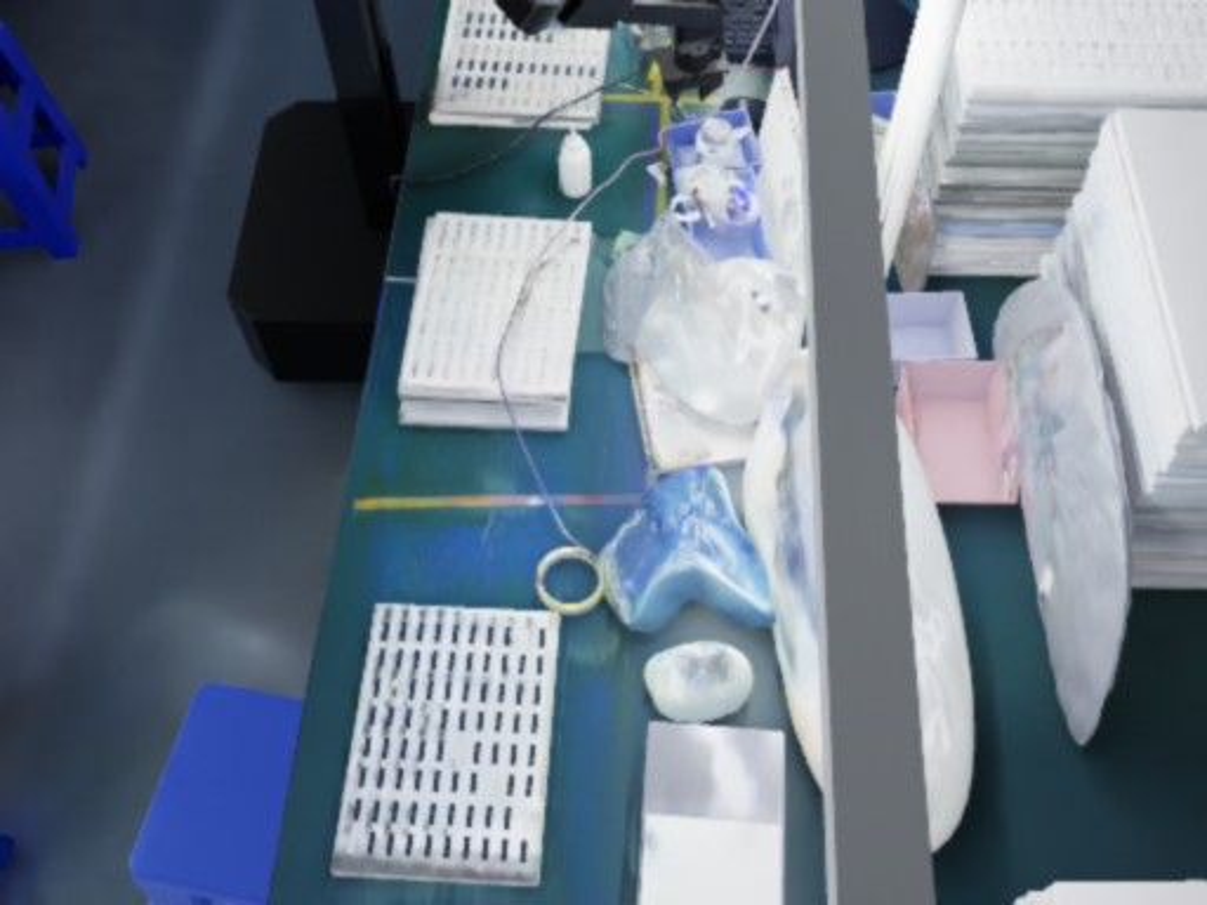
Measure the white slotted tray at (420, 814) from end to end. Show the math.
Actual span ≈ 31.8 cm
Edges: (435, 881), (456, 608)
Span in pixels = √((456 - 435)² + (881 - 608)²) = 274 px
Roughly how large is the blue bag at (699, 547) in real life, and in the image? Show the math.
Actual span ≈ 18.9 cm
Edges: (601, 552), (753, 545)
Span in pixels = √((753 - 601)² + (552 - 545)²) = 152 px
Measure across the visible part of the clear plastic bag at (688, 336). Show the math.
Actual span ≈ 20.5 cm
Edges: (662, 384), (734, 256)
Span in pixels = √((734 - 662)² + (384 - 256)²) = 147 px
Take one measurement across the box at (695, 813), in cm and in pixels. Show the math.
Actual span ≈ 15.2 cm
Edges: (641, 813), (785, 813)
Span in pixels = 785 - 641 = 144 px
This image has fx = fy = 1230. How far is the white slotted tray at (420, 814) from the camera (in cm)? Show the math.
Depth = focal length × actual span / span in pixels = 1230 × 31.8 / 274 = 142.8 cm
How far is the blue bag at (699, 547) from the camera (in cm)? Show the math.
Depth = focal length × actual span / span in pixels = 1230 × 18.9 / 152 = 152.9 cm
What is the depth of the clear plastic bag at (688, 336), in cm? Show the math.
Depth = focal length × actual span / span in pixels = 1230 × 20.5 / 147 = 171.5 cm
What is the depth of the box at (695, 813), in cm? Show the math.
Depth = focal length × actual span / span in pixels = 1230 × 15.2 / 144 = 129.8 cm
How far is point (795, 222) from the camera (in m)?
1.673
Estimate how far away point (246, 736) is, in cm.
171.6
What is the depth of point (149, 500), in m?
2.444
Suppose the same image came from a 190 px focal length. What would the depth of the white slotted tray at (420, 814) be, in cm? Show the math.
Depth = focal length × actual span / span in pixels = 190 × 31.8 / 274 = 22.1 cm
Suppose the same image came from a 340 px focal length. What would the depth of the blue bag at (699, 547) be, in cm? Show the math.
Depth = focal length × actual span / span in pixels = 340 × 18.9 / 152 = 42.3 cm
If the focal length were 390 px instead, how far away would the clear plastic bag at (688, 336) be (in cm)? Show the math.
Depth = focal length × actual span / span in pixels = 390 × 20.5 / 147 = 54.4 cm
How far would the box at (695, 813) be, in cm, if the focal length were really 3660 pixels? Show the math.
Depth = focal length × actual span / span in pixels = 3660 × 15.2 / 144 = 386.3 cm
